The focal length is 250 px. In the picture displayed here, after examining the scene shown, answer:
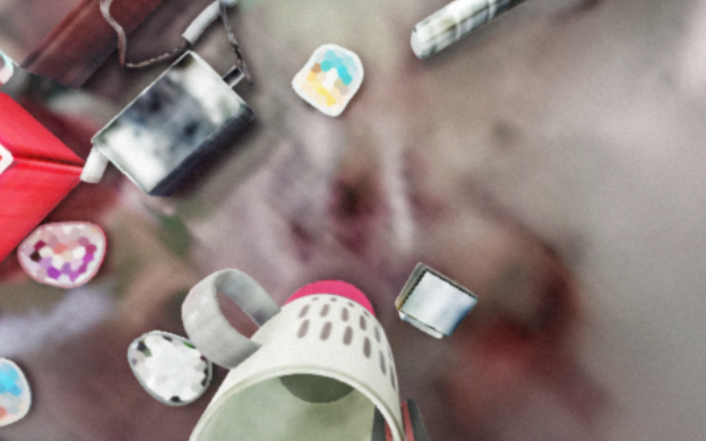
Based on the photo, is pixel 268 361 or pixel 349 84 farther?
pixel 349 84

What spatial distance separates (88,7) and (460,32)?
0.276 metres

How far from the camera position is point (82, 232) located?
238mm

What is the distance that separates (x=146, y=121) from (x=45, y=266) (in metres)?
0.154

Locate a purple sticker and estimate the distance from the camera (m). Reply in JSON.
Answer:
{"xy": [38, 257], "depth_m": 0.241}

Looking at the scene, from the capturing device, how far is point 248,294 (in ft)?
0.561

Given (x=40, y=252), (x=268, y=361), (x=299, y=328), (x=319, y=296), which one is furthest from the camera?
(x=40, y=252)

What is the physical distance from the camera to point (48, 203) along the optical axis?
231 millimetres

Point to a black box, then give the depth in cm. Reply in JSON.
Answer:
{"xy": [166, 130], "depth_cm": 21.0}

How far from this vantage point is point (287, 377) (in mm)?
200

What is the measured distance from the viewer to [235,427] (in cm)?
15.9

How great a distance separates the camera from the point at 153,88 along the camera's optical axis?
207mm

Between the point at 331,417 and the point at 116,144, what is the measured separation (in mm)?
264

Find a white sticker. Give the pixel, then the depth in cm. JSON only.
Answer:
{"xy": [187, 374], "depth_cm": 24.4}

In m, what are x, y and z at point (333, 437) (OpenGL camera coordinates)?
(-0.010, -0.151, -0.184)

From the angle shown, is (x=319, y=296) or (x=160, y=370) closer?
(x=319, y=296)

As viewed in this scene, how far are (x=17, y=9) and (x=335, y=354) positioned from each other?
311 mm

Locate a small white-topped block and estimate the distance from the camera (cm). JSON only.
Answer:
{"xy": [428, 286], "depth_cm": 19.3}

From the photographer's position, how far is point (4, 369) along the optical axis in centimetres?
24.8

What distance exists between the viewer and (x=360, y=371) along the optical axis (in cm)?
11.8

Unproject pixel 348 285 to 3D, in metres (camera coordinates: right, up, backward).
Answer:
(-0.001, -0.057, -0.231)
